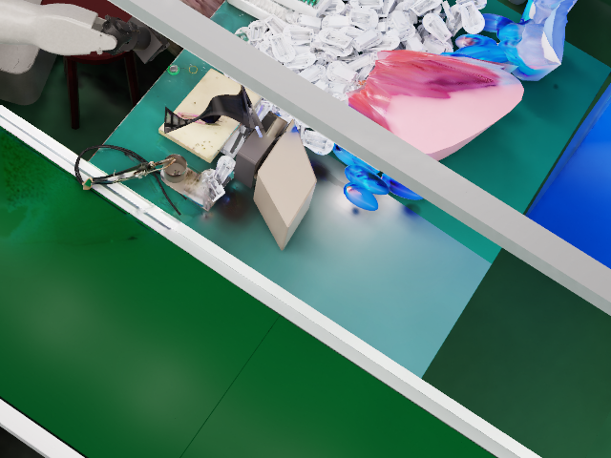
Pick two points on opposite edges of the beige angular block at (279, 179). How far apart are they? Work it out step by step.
Physical span ≈ 13.9 cm
Endpoints: (259, 167), (311, 199)
Span in the image = sqrt((311 - 259)^2 + (199 - 167)^2) = 61 px
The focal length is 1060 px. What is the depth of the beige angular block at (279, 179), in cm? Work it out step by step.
Depth = focal length * physical span / span in the image = 1060 * 13.9 / 61 = 241.5 cm
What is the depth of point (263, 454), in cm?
225.4
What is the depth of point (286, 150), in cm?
238.1
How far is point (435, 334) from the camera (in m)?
2.405
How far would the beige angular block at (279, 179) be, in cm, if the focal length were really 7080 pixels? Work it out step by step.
Depth = focal length * physical span / span in the image = 7080 * 13.9 / 61 = 1613.3 cm
